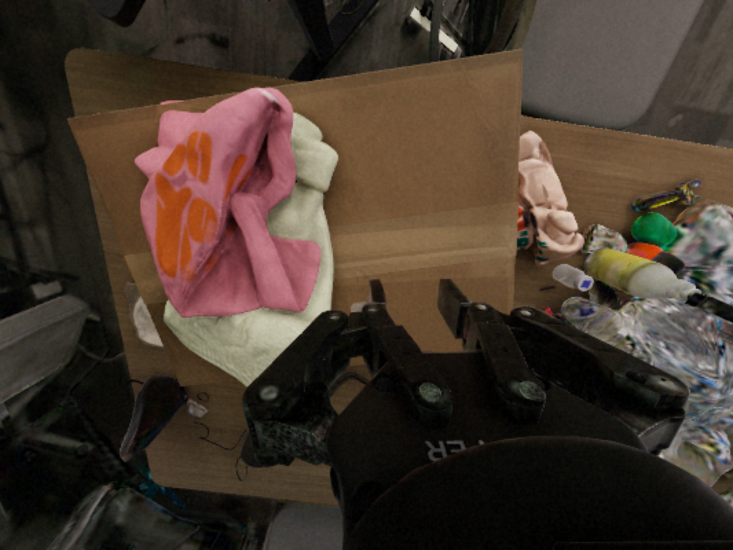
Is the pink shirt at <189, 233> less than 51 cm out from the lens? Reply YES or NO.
YES
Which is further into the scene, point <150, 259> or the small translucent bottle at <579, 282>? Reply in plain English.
The small translucent bottle at <579, 282> lies farther out.
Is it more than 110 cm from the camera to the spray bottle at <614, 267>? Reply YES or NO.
NO
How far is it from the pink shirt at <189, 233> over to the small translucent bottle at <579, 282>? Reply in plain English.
They're about 64.5 cm apart.
